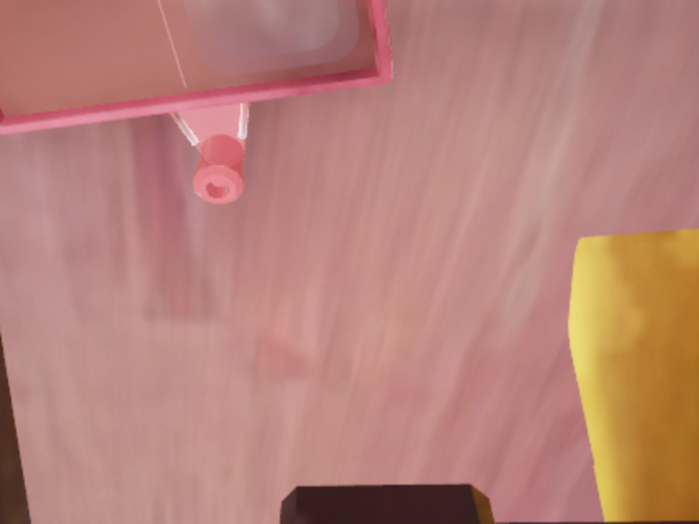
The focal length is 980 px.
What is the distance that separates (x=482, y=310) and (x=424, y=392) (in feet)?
0.129

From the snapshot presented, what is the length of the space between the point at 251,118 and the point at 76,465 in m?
0.157

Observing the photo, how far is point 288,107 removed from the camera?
0.749 feet

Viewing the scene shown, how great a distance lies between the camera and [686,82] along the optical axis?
8.89 inches

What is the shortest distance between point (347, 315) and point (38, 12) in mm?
139

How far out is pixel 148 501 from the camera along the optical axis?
1.125ft

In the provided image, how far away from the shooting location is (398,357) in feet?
0.957

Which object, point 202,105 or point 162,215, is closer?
point 202,105

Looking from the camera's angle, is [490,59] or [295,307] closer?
[490,59]

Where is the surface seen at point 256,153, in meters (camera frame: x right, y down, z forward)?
(-0.023, -0.027, 0.238)

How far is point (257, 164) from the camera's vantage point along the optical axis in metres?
0.240

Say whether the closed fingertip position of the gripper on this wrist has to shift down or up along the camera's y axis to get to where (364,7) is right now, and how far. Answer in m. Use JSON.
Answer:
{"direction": "up", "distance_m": 0.047}

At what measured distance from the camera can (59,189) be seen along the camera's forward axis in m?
0.244

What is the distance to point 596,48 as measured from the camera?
219mm

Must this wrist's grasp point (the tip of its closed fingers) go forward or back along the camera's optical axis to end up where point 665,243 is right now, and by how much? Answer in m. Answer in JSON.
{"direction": "back", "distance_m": 0.041}

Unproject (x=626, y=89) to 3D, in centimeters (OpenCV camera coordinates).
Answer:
(6.4, -4.0, 22.7)

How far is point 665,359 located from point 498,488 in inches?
10.36

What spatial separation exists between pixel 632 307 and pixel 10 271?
0.666 ft

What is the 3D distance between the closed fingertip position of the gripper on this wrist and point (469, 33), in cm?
11.1

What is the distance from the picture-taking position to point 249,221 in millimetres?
253

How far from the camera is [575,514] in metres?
0.354

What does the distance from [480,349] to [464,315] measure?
16 millimetres

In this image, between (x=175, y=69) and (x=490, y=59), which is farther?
(x=490, y=59)

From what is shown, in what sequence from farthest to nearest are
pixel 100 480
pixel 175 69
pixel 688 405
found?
pixel 100 480, pixel 175 69, pixel 688 405

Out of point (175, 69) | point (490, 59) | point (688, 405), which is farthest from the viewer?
point (490, 59)

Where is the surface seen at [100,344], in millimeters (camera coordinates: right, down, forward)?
(-73, 24, 285)

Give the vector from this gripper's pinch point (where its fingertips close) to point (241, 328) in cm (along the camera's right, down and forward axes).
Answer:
(-1.2, 1.5, 15.1)
